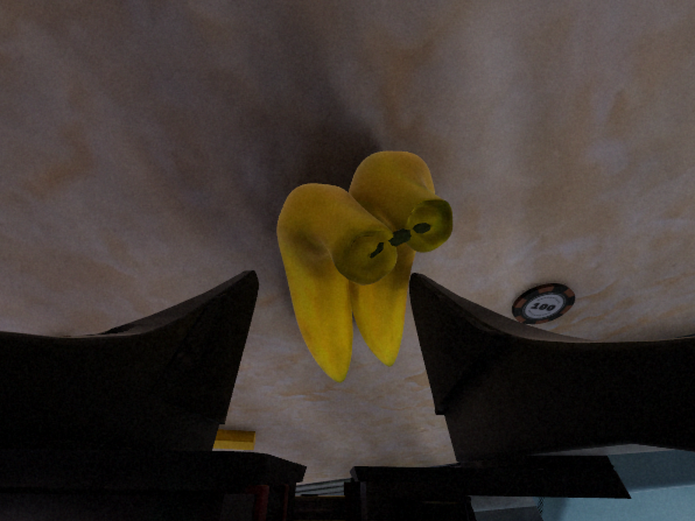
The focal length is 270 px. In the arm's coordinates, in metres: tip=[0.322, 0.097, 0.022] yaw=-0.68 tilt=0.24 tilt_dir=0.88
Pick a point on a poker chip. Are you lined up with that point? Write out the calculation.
Poker chip: at (541, 301)
Spot straight below the gripper: (332, 245)
Offset right in the picture ≈ 0.146 m
Offset up in the picture ≈ -0.052 m
Picture right, in the arm's axes = (cos(yaw), sin(yaw)) = (cos(-0.68), sin(-0.68)) = (0.778, -0.629)
Picture up, in the arm's axes = (-sin(yaw), cos(yaw)) = (0.629, 0.778)
Move = offset right × picture right + offset up × picture up = 0.146 × (0.778, -0.629) + (-0.052) × (0.629, 0.778) = (0.081, -0.132) m
New position = tip + move = (0.322, 0.097) + (0.081, -0.132) = (0.403, -0.035) m
Distance to move = √(0.081² + (-0.132)²) = 0.155 m
Lined up (within 0.02 m)? 0.155 ≥ 0.02, so no
